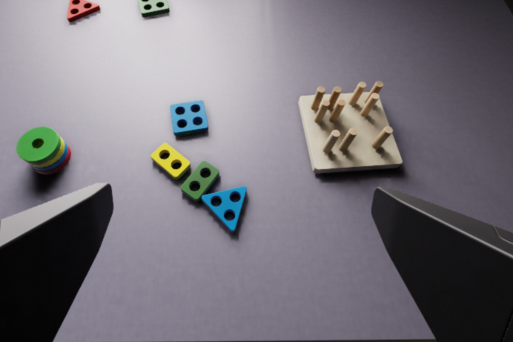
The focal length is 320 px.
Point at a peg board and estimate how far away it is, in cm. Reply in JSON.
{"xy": [350, 133], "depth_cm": 36.3}
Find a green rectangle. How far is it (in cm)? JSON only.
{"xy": [214, 172], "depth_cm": 38.0}
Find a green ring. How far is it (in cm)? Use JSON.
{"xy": [42, 159], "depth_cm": 35.6}
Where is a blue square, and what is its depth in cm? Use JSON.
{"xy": [180, 119], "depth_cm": 41.4}
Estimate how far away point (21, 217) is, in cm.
7.4
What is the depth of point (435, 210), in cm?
8.5
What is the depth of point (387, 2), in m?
0.548
